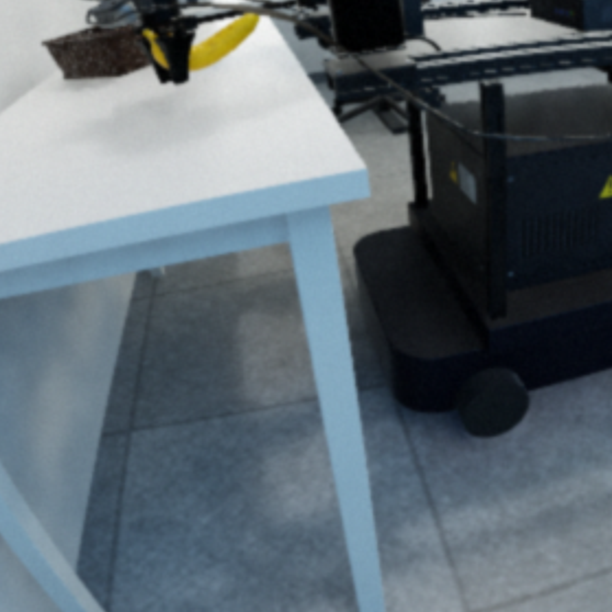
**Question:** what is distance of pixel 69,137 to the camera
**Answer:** Roughly 732 mm

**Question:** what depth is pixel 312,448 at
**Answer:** Roughly 1254 mm

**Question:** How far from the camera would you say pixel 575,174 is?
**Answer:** Roughly 1046 mm

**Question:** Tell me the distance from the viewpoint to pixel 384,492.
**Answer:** Roughly 1128 mm

